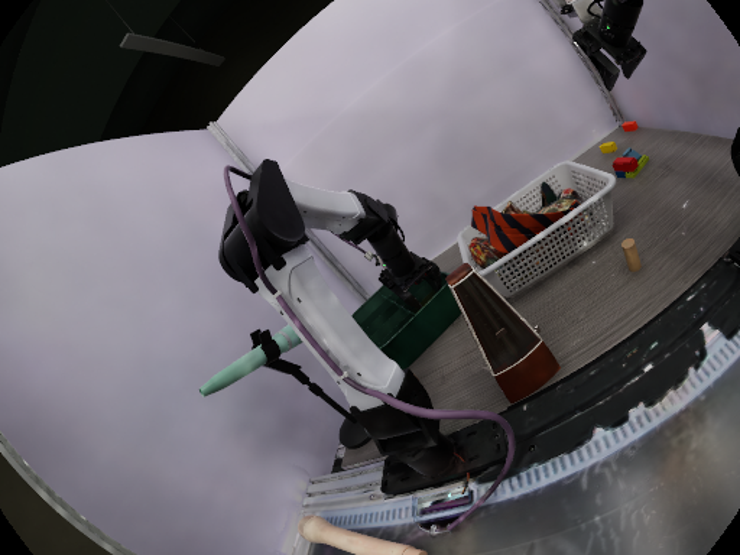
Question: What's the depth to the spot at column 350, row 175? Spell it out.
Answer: nine hundred eighty millimetres

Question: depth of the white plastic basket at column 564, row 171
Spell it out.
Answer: five hundred ninety millimetres

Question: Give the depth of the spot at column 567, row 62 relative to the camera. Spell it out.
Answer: six hundred seventy-seven millimetres

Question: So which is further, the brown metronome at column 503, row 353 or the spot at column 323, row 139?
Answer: the spot at column 323, row 139

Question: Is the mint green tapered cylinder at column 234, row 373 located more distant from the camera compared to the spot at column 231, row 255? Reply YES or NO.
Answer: YES

